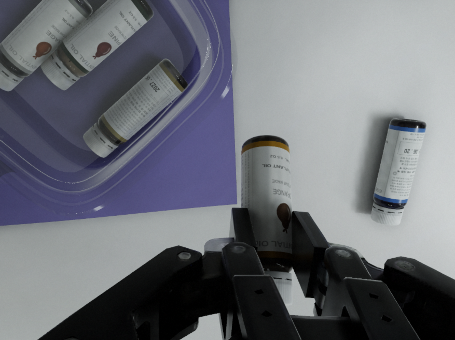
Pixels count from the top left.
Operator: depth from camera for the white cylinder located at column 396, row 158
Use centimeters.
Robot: 26.7
